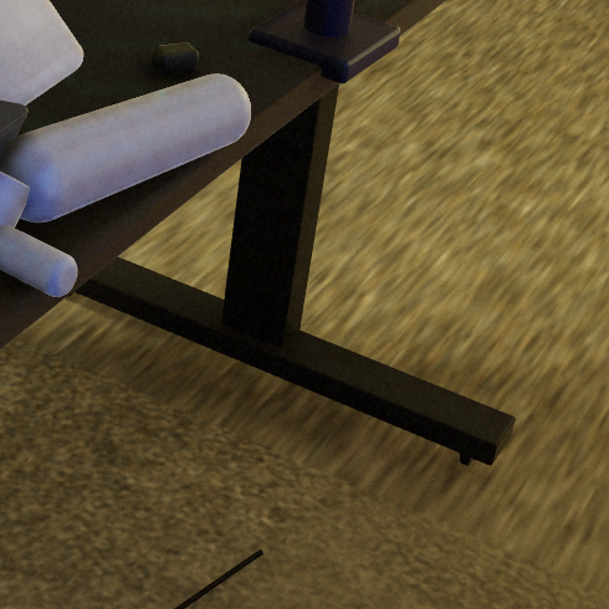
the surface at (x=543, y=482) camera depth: 1.66 m.
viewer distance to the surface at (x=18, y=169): 0.54 m.
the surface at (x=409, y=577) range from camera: 1.51 m.
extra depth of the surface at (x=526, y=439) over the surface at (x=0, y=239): 1.19 m.
